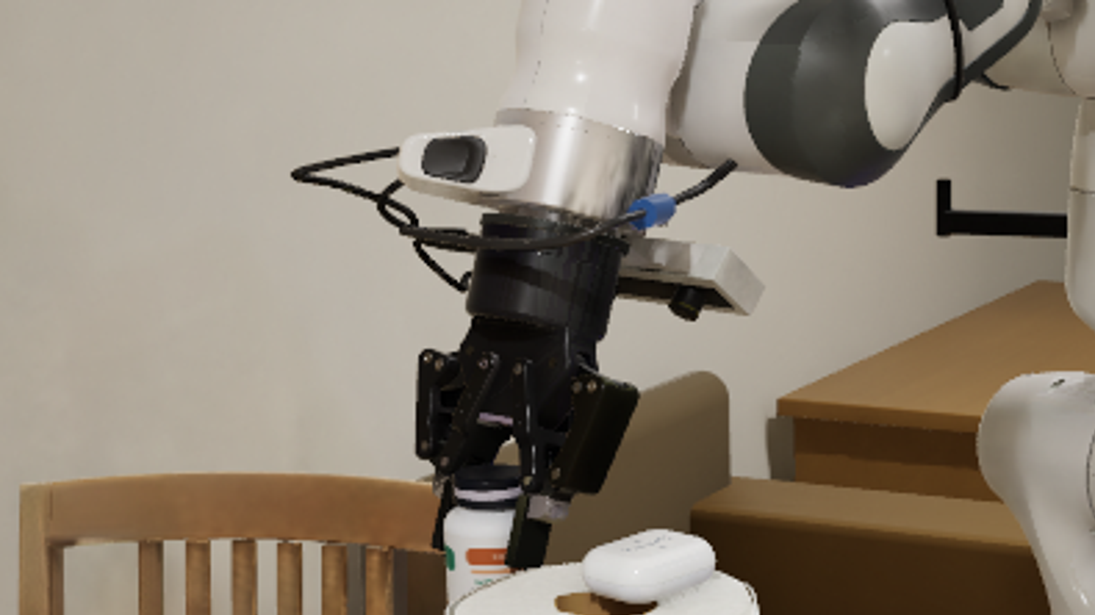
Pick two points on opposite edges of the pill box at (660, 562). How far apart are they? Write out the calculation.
Actual span ~ 6.1 cm
Opposite edges: (585, 586), (711, 547)
Span in pixels = sqrt((711 - 585)**2 + (586 - 547)**2) = 132 px
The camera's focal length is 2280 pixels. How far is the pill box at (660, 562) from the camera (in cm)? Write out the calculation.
Distance = focal length * actual span / span in pixels = 2280 * 6.1 / 132 = 105.4 cm
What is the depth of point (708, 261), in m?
1.181
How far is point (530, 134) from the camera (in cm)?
113.2
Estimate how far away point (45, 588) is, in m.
2.151
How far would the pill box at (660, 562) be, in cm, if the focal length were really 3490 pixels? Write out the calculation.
Distance = focal length * actual span / span in pixels = 3490 * 6.1 / 132 = 161.3 cm
